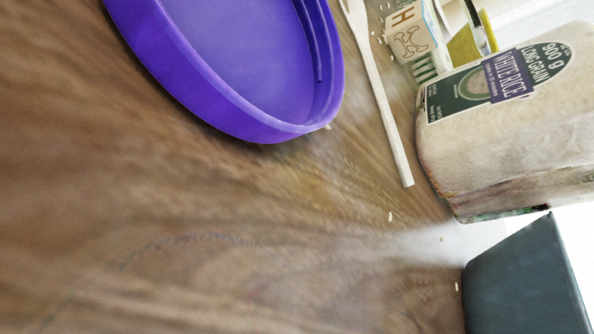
Q: Which object, the off-white spoon at (355,14) or the spot at pixel (209,292), has more distance to the camera?
A: off-white spoon at (355,14)
Q: Estimate depth: the wooden letter block at (405,44). Give it in cm.
A: 27.2
Q: depth from camera for the spot at pixel (467,49)
Give it in cm.
A: 42.4
Q: Judging from the image, how far is the spot at pixel (179,92) from the spot at pixel (544,267) (cm)?
A: 22.9
Q: depth of the spot at pixel (390,206)
Give it in cm.
A: 19.0
Q: Determine the distance from the off-white spoon at (355,14) to the wooden letter block at (405,44). Give it in cm.
A: 6.4
Q: What distance is the spot at pixel (220,285) from the camera at (cm)?
A: 8.6
Q: Out of the spot at pixel (319,315) and the spot at pixel (179,92), which one is the farther away?
A: spot at pixel (319,315)
